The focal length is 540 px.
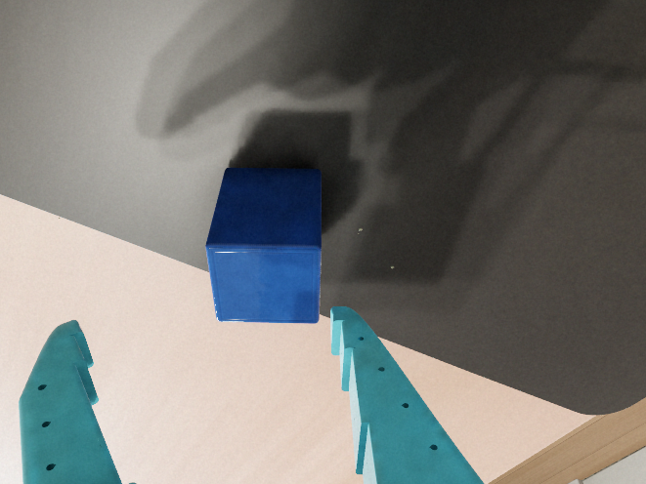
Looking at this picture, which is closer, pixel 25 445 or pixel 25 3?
pixel 25 445

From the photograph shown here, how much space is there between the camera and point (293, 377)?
0.23m

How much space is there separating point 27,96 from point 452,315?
155 mm

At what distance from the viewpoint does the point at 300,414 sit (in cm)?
24.7

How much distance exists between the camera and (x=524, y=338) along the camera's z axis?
210 mm

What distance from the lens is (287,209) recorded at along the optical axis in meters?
0.14

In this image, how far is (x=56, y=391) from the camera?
0.10 m

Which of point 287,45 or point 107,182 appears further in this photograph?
point 107,182

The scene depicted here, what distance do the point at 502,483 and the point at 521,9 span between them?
1.98 m

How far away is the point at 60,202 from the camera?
16.8cm

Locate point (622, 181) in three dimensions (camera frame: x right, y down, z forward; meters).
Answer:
(0.089, -0.018, 0.164)

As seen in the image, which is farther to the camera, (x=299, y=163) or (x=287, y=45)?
(x=299, y=163)

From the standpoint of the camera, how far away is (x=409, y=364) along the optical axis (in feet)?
0.73

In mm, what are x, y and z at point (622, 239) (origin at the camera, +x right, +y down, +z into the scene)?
(96, -1, 179)

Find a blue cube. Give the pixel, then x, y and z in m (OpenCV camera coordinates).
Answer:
(251, 280), at (-0.018, 0.010, 0.139)

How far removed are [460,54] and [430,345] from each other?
115 millimetres

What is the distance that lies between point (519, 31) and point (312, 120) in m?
0.06

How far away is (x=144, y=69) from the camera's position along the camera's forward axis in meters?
0.14
